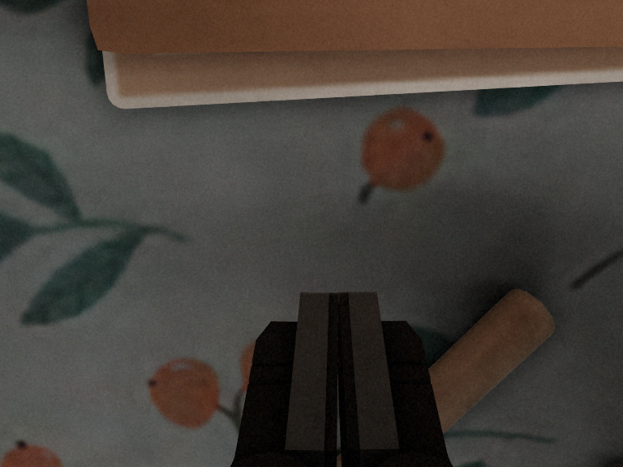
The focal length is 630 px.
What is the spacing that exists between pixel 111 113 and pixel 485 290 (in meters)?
0.117

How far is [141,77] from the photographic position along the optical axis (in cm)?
15.8

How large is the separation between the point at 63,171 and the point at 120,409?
0.078 m

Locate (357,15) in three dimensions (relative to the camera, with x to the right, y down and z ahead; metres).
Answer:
(0.011, -0.052, 0.148)

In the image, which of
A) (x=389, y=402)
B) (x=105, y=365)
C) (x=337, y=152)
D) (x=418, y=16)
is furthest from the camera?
(x=105, y=365)

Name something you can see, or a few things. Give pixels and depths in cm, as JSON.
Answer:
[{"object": "wooden dowel", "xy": [474, 362], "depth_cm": 17.5}]

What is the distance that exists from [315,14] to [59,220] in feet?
0.304

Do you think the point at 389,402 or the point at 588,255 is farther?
the point at 588,255

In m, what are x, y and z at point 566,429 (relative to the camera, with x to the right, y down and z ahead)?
(0.083, 0.063, 0.200)

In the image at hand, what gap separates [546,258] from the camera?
18.1cm

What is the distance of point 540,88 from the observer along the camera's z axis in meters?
0.165

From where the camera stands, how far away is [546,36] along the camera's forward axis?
5.85 inches

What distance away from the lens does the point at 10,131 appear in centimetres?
17.1

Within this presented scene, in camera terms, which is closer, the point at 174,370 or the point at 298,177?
the point at 298,177

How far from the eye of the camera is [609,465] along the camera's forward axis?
204 millimetres

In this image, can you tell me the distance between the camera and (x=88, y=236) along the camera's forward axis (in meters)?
0.181

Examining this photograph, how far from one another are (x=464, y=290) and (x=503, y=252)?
1.6 cm

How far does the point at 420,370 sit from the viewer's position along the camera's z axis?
0.318 feet
